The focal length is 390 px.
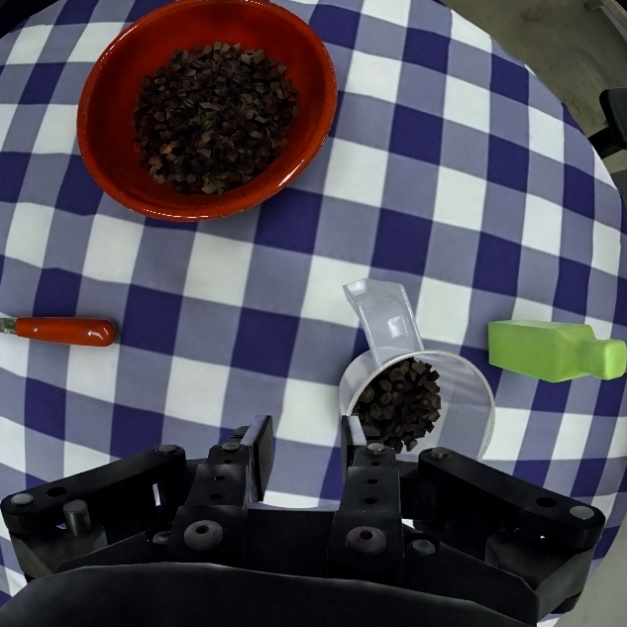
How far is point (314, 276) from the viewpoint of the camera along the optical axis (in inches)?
10.43

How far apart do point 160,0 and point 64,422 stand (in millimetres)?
359

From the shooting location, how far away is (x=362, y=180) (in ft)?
0.871

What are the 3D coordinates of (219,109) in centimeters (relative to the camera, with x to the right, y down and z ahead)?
(-6.3, -13.4, 23.0)

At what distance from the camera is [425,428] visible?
241 mm

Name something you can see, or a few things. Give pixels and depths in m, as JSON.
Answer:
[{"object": "red bowl", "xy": [225, 17], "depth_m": 0.212}, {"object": "green bottle", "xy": [545, 362], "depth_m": 0.205}]

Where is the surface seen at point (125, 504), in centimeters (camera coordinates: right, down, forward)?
(-4.8, 4.9, 8.4)

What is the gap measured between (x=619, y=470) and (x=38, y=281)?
56.2 centimetres

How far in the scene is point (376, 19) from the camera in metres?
0.262

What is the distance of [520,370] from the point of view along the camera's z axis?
0.233 meters

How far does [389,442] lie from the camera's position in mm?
237

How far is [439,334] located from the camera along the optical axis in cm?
27.4

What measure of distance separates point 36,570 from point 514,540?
0.102 m

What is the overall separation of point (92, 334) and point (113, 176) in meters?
0.107

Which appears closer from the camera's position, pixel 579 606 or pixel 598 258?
pixel 598 258

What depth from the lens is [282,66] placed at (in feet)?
0.772

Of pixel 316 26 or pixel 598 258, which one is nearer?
pixel 316 26

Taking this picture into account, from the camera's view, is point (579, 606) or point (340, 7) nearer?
point (340, 7)
